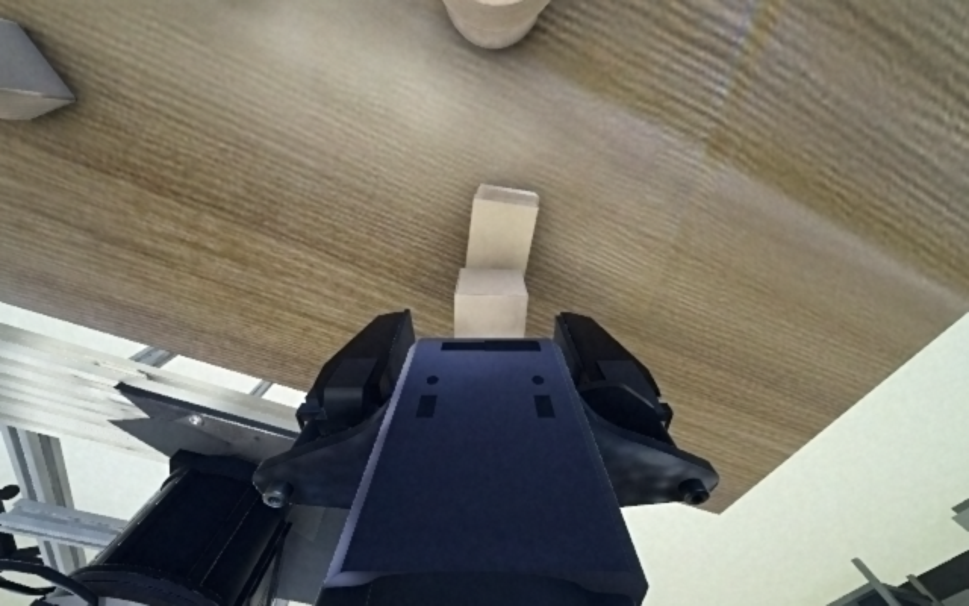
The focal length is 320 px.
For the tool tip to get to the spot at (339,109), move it 3 in to the left, 3 in up and 3 in forward.
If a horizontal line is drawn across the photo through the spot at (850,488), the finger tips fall above it.
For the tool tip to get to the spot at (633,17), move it 2 in to the right, 5 in up and 3 in forward.
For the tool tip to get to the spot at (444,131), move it 1 in to the left, 3 in up and 3 in forward.
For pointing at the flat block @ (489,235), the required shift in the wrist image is up.
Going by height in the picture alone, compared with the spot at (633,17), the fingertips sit lower.
